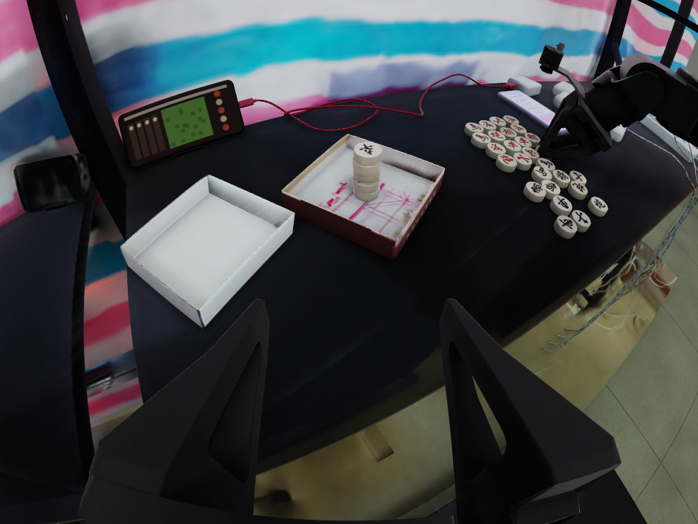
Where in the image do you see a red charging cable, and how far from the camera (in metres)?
(285,114), 0.436 metres

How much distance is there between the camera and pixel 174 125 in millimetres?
390

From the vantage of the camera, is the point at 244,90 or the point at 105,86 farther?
the point at 244,90

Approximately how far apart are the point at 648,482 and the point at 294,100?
4.831ft

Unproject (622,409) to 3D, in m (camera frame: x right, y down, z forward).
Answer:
(0.939, 0.511, 0.863)

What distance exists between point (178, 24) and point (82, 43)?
115 mm

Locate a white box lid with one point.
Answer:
[222, 220]

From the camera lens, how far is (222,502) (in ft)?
0.236

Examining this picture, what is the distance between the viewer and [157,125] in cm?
38.1

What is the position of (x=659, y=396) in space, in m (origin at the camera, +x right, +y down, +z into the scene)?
(1.168, 0.509, 0.869)

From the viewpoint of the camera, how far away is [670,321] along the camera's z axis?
41.83 inches

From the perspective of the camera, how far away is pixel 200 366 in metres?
0.080

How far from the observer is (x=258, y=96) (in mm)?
448

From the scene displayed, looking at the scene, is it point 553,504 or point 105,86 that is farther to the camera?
point 105,86

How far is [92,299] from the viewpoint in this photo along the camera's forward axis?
535 millimetres

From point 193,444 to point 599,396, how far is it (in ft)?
4.223

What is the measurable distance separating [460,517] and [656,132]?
0.891m

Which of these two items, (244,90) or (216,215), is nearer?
(216,215)

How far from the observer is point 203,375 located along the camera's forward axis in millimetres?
77

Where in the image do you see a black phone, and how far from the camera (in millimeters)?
(140, 126), 372 millimeters
